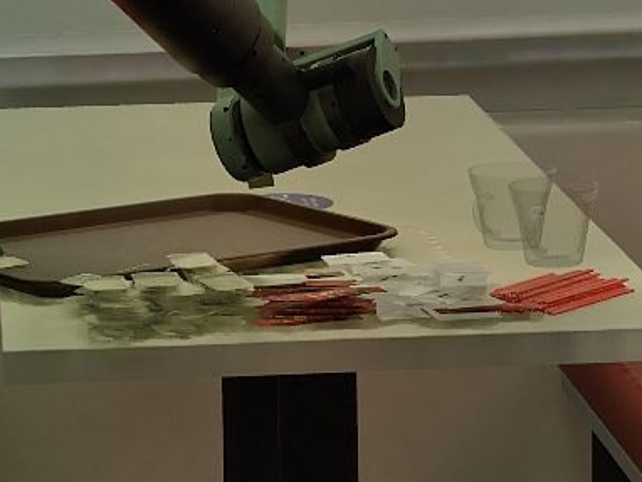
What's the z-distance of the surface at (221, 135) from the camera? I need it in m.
2.80 m

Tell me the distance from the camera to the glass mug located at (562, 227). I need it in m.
3.47 m

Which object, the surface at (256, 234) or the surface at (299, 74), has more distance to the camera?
the surface at (256, 234)

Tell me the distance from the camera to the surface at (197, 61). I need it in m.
2.67 m

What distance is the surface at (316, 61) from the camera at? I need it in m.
2.83 m

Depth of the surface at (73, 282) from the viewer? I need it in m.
3.31 m

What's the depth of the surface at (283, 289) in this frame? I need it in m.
3.33 m

